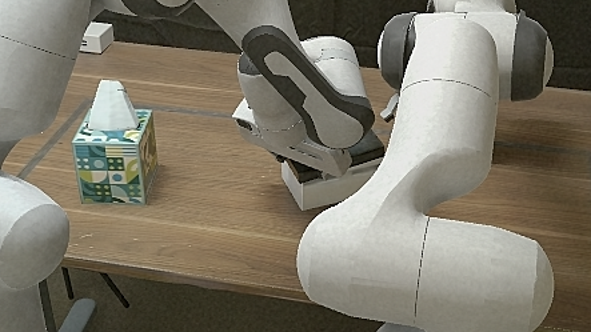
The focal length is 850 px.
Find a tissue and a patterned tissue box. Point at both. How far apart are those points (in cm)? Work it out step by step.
Tissue: pixel (110, 99), depth ≈ 145.2 cm
Patterned tissue box: pixel (111, 175), depth ≈ 145.2 cm
Difference across the image ≈ 12.9 cm
Depth difference = 145.2 - 145.2 = 0.0 cm
Total distance = √(difference across the image² + depth difference²) = √(12.9² + 0.0²) = 12.9 cm
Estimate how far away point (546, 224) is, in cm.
146.5
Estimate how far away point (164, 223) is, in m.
1.447
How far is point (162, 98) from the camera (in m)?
1.807
